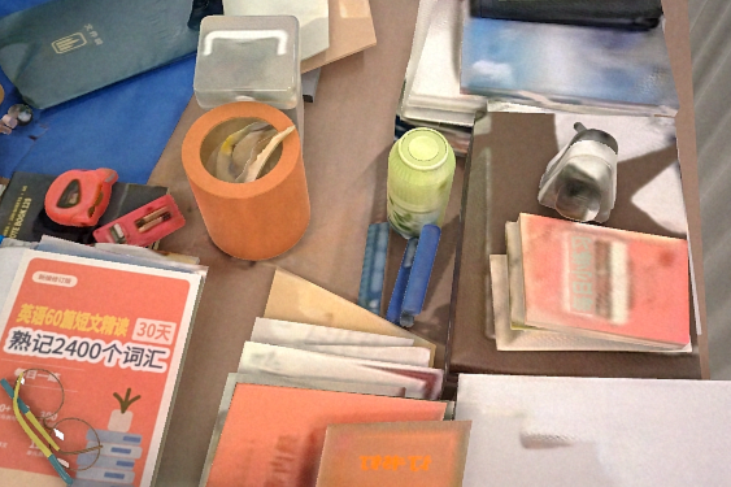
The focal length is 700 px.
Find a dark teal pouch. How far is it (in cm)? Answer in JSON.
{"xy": [72, 56], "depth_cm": 106.2}
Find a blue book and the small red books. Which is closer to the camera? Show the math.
Blue book: at (553, 77), depth ≈ 91.6 cm
Small red books: at (578, 283), depth ≈ 72.9 cm
Compare the depths: 72.9 < 91.6
Answer: small red books
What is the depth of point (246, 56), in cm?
85.0
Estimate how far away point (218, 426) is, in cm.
71.0
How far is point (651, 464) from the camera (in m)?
0.672
